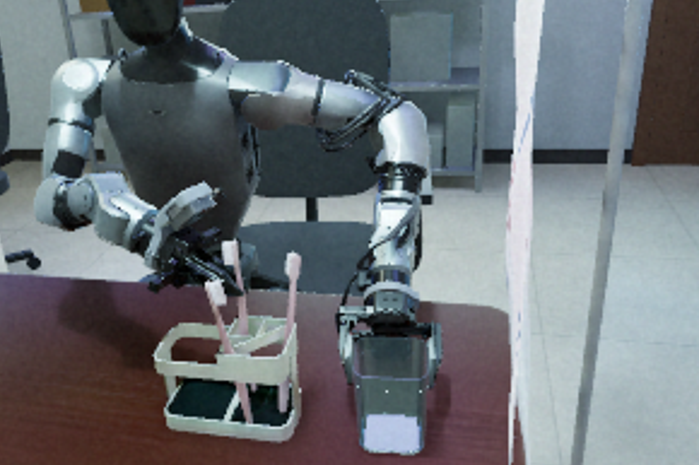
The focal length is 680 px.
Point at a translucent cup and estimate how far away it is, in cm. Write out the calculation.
Position in the image: (403, 389)
Opposite edges: (390, 337), (390, 452)
Size in pixels = 452 - 337 = 115 px
Real size ~ 11.9 cm
Distance from the camera = focal length * real size / size in pixels = 680 * 11.9 / 115 = 70.4 cm
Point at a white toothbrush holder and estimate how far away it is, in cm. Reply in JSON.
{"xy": [213, 401], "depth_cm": 80.4}
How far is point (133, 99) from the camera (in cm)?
94.6
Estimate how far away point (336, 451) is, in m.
0.724
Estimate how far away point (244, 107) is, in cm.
91.7
